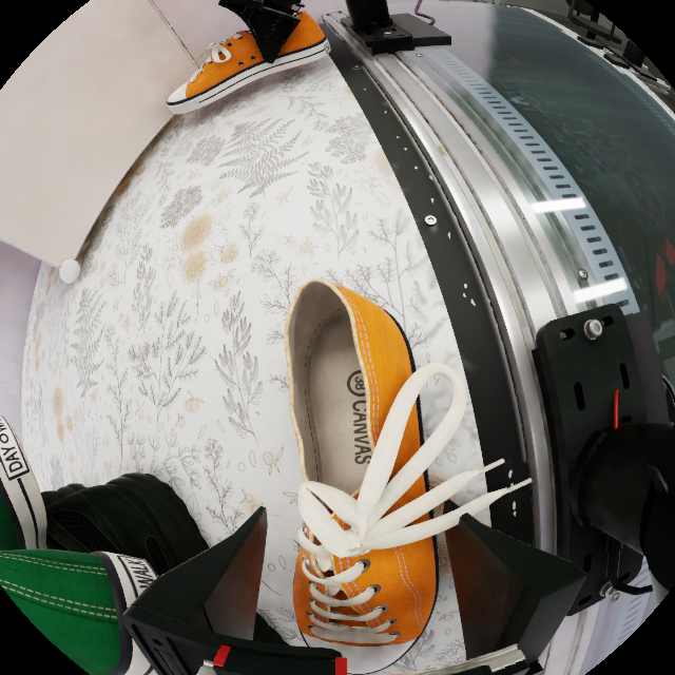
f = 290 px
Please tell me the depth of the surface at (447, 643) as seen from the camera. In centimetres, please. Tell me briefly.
It's about 11.1 cm away.
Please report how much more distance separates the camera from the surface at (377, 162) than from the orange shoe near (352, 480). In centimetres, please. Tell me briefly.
The surface at (377, 162) is 6.5 cm farther back.
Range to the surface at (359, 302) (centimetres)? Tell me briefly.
I'd estimate 11.5 cm.
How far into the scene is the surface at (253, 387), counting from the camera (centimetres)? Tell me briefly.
The depth is 18.9 cm.
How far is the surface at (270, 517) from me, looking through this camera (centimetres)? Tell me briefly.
16.5 cm from the camera.
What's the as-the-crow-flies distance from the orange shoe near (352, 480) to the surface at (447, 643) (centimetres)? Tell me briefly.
Roughly 16.2 cm in a straight line.
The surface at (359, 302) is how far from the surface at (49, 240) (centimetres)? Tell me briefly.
I get 43.4 cm.
